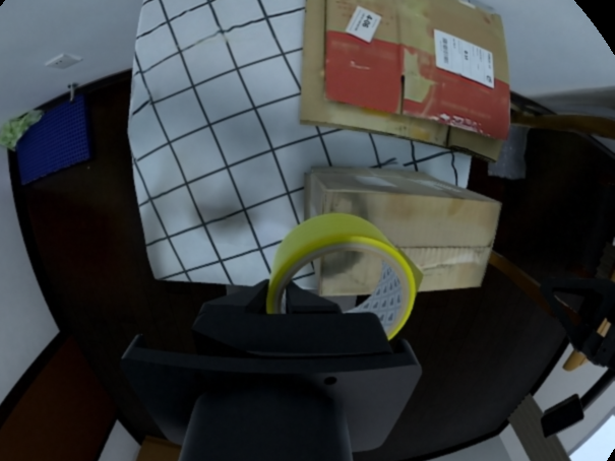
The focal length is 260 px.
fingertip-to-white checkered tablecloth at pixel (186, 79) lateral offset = Left 15.6 centimetres.
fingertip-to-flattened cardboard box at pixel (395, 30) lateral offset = Right 17.0 centimetres.
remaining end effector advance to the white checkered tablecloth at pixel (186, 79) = 26.0 centimetres.
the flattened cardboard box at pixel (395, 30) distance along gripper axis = 23.6 centimetres.
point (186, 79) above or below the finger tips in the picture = Above.
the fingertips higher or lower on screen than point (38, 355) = Higher.
